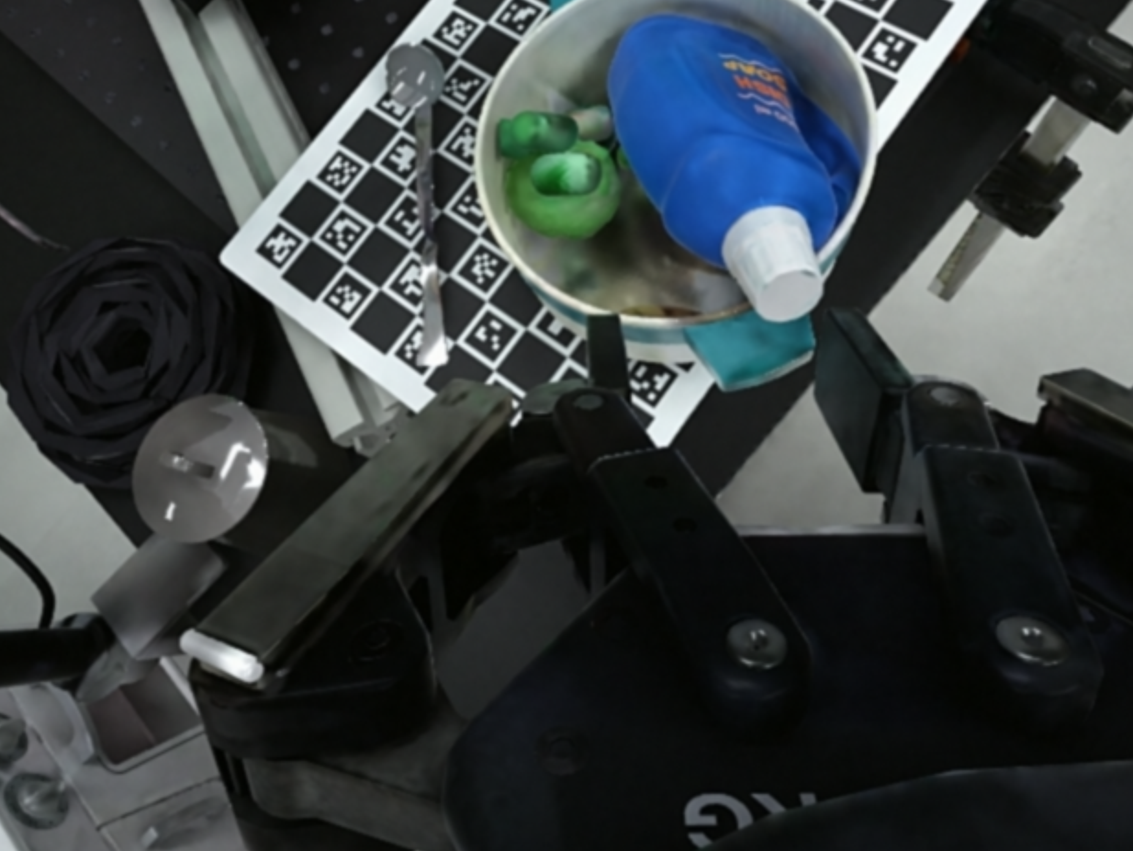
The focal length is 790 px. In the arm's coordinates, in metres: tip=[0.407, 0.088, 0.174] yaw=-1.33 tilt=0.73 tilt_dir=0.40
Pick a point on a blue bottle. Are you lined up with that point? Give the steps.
Blue bottle: pixel (724, 157)
Spot straight below the gripper: (714, 462)
Offset right in the picture ≈ 0.006 m
Offset up in the picture ≈ 0.065 m
Picture right, in the arm's axes = (cos(yaw), sin(yaw)) = (cos(-1.33), sin(-1.33)) = (0.238, -0.971)
Picture up, in the arm's axes = (-sin(yaw), cos(yaw)) = (0.971, 0.238)
Move = offset right * picture right + offset up * picture up = 0.006 * (0.238, -0.971) + 0.065 * (0.971, 0.238) = (0.065, 0.010) m
Target = tip + move = (0.407, 0.088) + (0.065, 0.010) = (0.472, 0.098) m
Length of the move = sqrt(0.065^2 + 0.010^2) = 0.066 m
Lined up (within 0.02 m)? 0.066 >= 0.02, so no
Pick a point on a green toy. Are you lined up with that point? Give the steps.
Green toy: pixel (546, 147)
Spot straight below the gripper: (714, 462)
Offset right in the picture ≈ -0.051 m
Offset up in the picture ≈ 0.092 m
Picture right, in the arm's axes = (cos(yaw), sin(yaw)) = (cos(-1.33), sin(-1.33)) = (0.238, -0.971)
Picture up, in the arm's axes = (-sin(yaw), cos(yaw)) = (0.971, 0.238)
Move = offset right * picture right + offset up * picture up = -0.051 * (0.238, -0.971) + 0.092 * (0.971, 0.238) = (0.077, 0.071) m
Target = tip + move = (0.407, 0.088) + (0.077, 0.071) = (0.484, 0.159) m
Length of the move = sqrt(0.077^2 + 0.071^2) = 0.105 m
Lined up (within 0.02 m)? 0.105 >= 0.02, so no
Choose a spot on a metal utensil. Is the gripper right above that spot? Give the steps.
Metal utensil: pixel (414, 67)
Spot straight below the gripper: (714, 462)
Offset right in the picture ≈ -0.116 m
Offset up in the picture ≈ 0.160 m
Picture right, in the arm's axes = (cos(yaw), sin(yaw)) = (cos(-1.33), sin(-1.33)) = (0.238, -0.971)
Picture up, in the arm's axes = (-sin(yaw), cos(yaw)) = (0.971, 0.238)
Move = offset right * picture right + offset up * picture up = -0.116 * (0.238, -0.971) + 0.160 * (0.971, 0.238) = (0.128, 0.151) m
Target = tip + move = (0.407, 0.088) + (0.128, 0.151) = (0.535, 0.239) m
Length of the move = sqrt(0.128^2 + 0.151^2) = 0.198 m
Lined up (within 0.02 m)? 0.198 >= 0.02, so no
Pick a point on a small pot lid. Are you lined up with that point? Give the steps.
Small pot lid: pixel (206, 438)
Spot straight below the gripper: (714, 462)
Offset right in the picture ≈ -0.188 m
Offset up in the picture ≈ 0.004 m
Picture right, in the arm's axes = (cos(yaw), sin(yaw)) = (cos(-1.33), sin(-1.33)) = (0.238, -0.971)
Picture up, in the arm's axes = (-sin(yaw), cos(yaw)) = (0.971, 0.238)
Move = offset right * picture right + offset up * picture up = -0.188 * (0.238, -0.971) + 0.004 * (0.971, 0.238) = (-0.041, 0.183) m
Target = tip + move = (0.407, 0.088) + (-0.041, 0.183) = (0.366, 0.271) m
Length of the move = sqrt((-0.041)^2 + 0.183^2) = 0.188 m
Lined up (within 0.02 m)? 0.188 >= 0.02, so no
